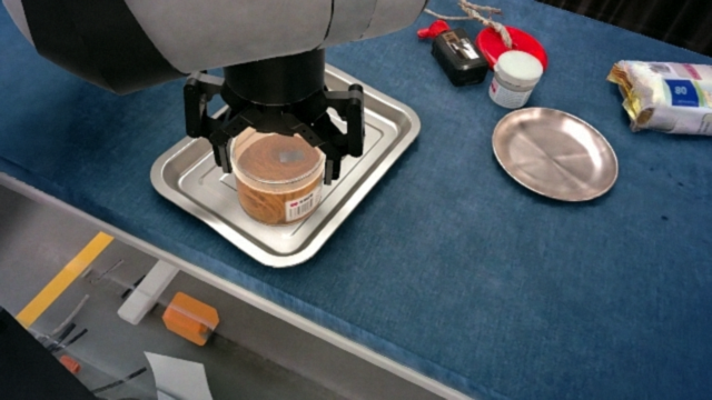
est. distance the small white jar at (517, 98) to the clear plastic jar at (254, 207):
340mm
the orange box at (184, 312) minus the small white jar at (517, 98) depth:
545mm
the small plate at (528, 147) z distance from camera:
584mm
